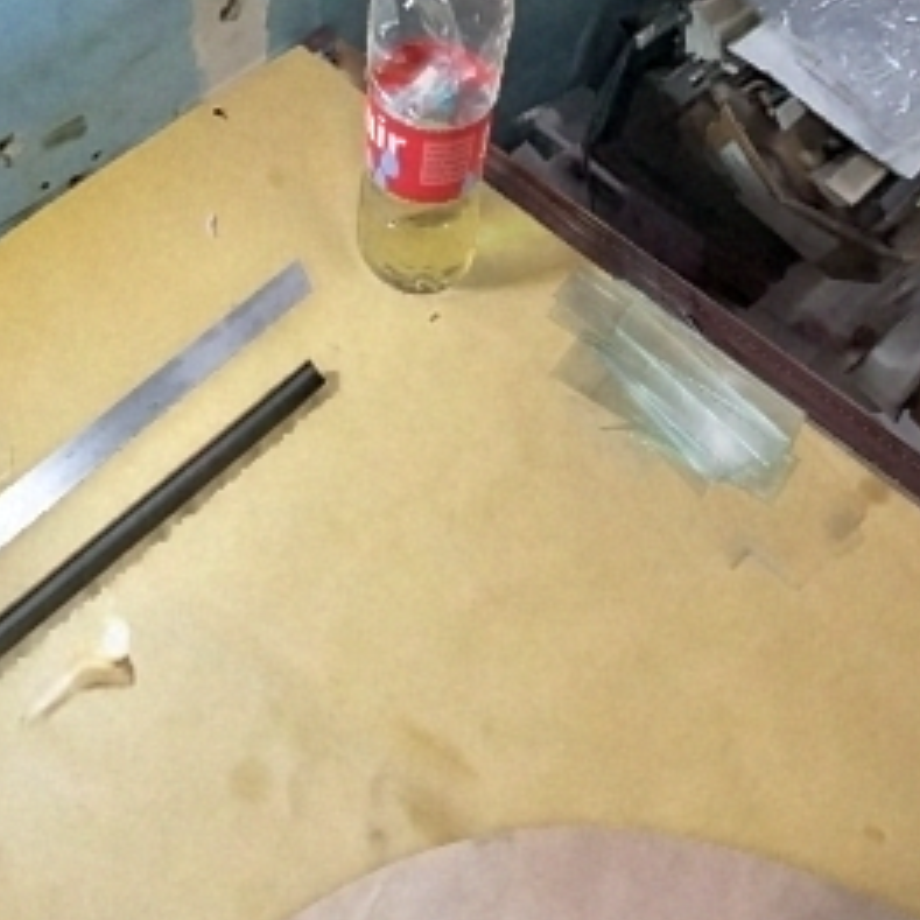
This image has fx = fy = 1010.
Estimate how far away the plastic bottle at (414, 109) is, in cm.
60.3
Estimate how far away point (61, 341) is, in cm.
72.0
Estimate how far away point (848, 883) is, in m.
0.549
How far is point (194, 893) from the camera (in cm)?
54.0
